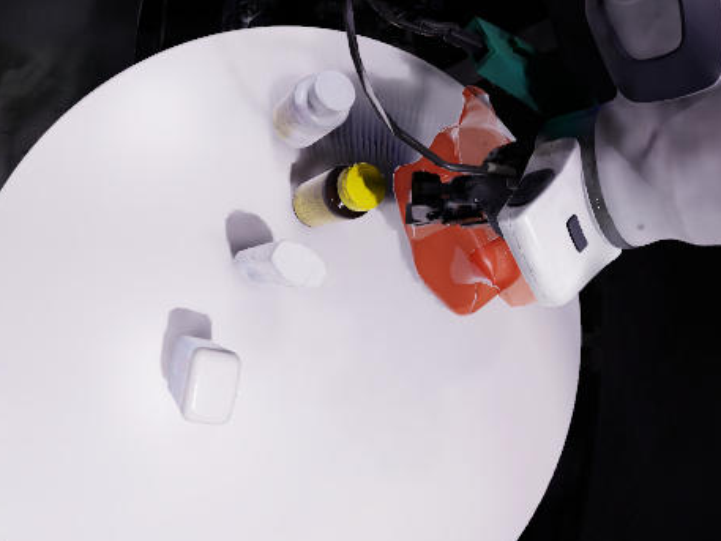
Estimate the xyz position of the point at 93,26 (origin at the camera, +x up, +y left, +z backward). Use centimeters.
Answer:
(90.2, 90.6, -117.5)

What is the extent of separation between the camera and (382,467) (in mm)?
493

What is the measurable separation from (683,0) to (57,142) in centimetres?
46.6

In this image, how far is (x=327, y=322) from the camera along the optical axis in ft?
1.500

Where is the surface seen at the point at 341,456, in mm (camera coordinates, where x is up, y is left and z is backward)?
(-211, 18, -464)

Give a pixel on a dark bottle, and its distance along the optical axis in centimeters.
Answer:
(319, 210), 39.1 centimeters

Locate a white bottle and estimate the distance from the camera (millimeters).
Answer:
(287, 112), 384 millimeters

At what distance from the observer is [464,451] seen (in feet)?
1.848

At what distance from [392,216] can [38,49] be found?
4.741 feet

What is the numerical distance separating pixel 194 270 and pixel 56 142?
0.185m

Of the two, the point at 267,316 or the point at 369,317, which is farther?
the point at 369,317

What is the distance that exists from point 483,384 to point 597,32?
18.90 inches

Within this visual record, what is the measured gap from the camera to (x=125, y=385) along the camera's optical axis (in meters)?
0.350

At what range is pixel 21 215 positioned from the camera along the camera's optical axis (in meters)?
0.303

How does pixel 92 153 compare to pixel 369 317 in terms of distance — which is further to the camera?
pixel 369 317

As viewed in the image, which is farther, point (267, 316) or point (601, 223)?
point (267, 316)

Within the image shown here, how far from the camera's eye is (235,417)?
0.404 meters

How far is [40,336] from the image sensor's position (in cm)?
31.1

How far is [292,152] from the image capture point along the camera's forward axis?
0.440 metres
